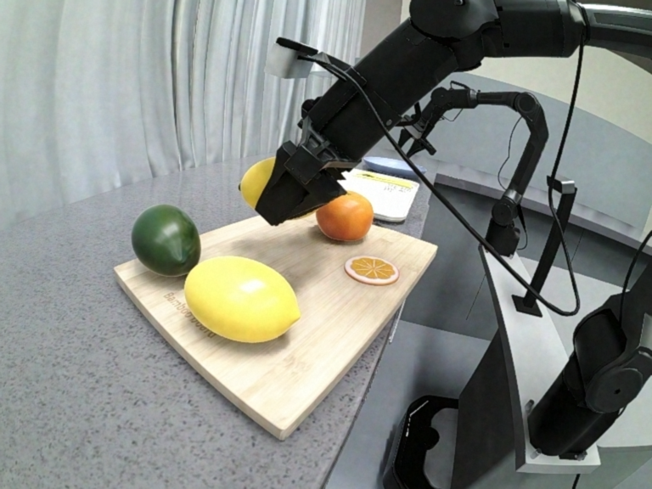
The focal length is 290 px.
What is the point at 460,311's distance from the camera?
137.1 centimetres

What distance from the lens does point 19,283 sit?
0.197 metres

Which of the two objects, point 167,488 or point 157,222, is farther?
point 157,222

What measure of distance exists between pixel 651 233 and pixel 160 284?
1.335 ft

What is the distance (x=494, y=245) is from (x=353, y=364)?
65.8 centimetres

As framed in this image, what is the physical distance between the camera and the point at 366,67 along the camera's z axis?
18.6cm

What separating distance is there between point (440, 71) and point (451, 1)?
0.057 metres

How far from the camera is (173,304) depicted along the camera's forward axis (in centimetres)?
21.0

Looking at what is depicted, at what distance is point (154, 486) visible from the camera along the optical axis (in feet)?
0.310

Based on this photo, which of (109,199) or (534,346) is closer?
(534,346)

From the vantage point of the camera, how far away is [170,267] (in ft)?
0.701

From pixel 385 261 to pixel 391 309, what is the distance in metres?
0.081

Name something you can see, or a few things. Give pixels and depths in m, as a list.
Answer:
- light blue plate [378,161]: 1.038 m
- orange slice [362,266]: 0.296 m
- yellow fruit [220,300]: 0.159 m
- dark green fruit [175,245]: 0.212 m

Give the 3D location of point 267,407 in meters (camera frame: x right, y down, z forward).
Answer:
(-0.032, 0.091, 0.143)

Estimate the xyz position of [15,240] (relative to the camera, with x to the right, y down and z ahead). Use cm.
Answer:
(-48.6, -0.6, 26.9)

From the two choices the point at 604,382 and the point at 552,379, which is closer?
the point at 604,382

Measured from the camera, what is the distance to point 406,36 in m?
0.166

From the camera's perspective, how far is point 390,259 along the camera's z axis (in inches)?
12.87
